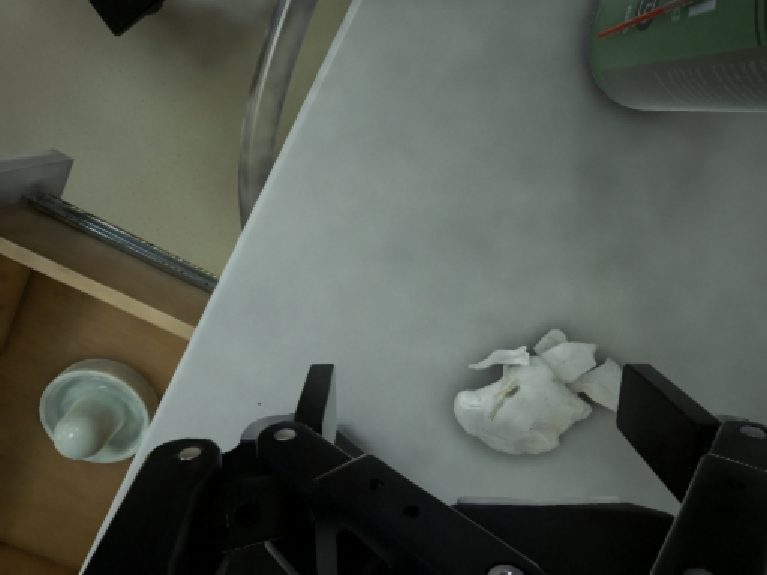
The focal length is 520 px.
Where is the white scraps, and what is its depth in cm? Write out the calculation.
Pixel: (516, 426)
Edge pixels: (467, 432), (594, 360)
Span in pixels = sqrt((594 - 467)^2 + (432 - 360)^2) = 146 px
Actual span: about 8.2 cm
Depth = focal length * actual span / span in pixels = 520 * 8.2 / 146 = 29.2 cm
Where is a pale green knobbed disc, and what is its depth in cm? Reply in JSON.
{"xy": [108, 426], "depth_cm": 46.0}
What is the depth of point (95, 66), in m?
1.045
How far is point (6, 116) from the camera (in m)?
1.074
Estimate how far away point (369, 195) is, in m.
0.274
